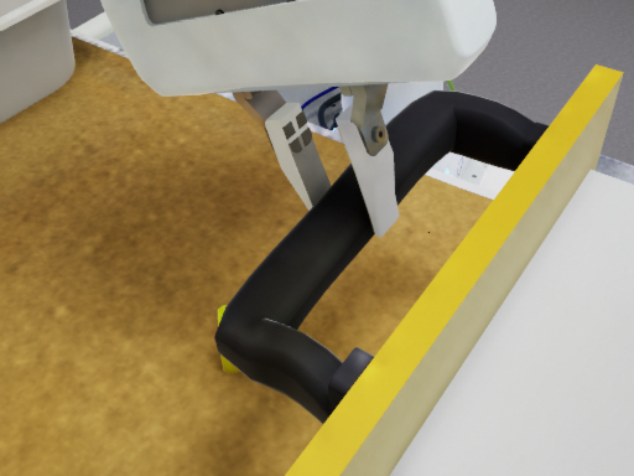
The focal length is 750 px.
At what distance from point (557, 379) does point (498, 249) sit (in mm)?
77

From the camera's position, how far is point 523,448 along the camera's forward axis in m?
0.342

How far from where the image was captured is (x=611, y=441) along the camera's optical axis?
34.2 centimetres

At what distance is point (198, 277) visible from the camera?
1.906 ft

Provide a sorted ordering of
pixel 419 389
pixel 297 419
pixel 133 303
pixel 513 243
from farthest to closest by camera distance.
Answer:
pixel 133 303 → pixel 297 419 → pixel 513 243 → pixel 419 389

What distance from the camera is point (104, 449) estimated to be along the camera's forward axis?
1.563 ft

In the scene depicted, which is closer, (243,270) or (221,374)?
(221,374)

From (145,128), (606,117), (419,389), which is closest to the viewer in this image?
(419,389)

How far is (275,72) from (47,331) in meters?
0.306

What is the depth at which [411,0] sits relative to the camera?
0.918 feet

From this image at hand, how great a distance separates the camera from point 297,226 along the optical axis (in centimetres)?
38.7

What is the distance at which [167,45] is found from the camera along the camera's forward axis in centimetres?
37.8

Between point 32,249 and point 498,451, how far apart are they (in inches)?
16.60

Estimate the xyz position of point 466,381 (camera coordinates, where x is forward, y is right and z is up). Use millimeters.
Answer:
(368, 74, -71)

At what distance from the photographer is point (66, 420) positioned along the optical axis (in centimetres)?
49.2

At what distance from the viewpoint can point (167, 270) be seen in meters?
0.587

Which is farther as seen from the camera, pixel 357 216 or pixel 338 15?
pixel 357 216

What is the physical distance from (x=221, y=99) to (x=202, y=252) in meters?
0.216

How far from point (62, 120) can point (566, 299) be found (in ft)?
1.744

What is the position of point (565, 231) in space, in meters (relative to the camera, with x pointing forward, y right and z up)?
(0.437, 0.145, 0.004)

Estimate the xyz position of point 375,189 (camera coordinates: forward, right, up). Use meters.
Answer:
(0.370, 0.029, 0.024)

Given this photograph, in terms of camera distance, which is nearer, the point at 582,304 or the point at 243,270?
the point at 582,304

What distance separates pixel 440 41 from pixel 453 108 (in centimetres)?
15.3
